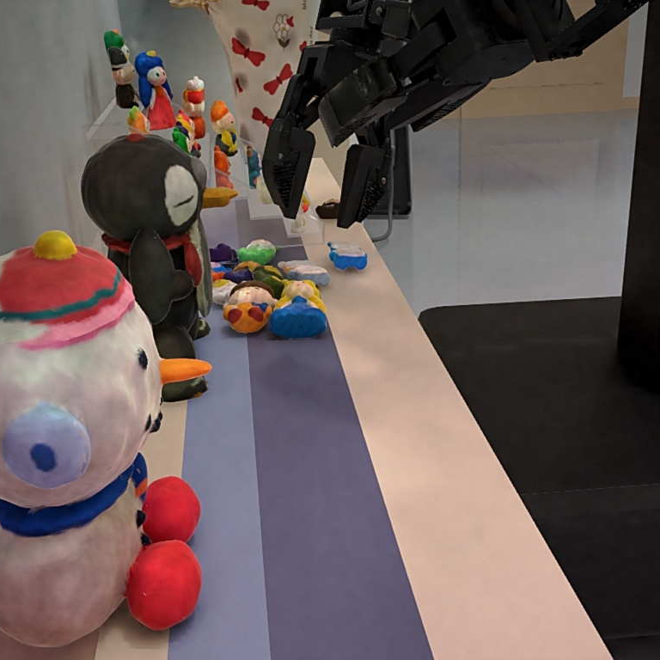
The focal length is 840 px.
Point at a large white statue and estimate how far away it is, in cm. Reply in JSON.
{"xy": [79, 410], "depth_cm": 34.7}
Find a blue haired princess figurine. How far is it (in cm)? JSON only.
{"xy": [155, 73], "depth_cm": 106.9}
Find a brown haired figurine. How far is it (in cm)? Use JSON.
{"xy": [244, 309], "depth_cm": 74.0}
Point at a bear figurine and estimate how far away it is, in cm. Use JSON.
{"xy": [296, 272], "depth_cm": 84.3}
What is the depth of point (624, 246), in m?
2.347
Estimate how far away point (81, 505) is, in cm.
38.6
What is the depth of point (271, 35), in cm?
121.0
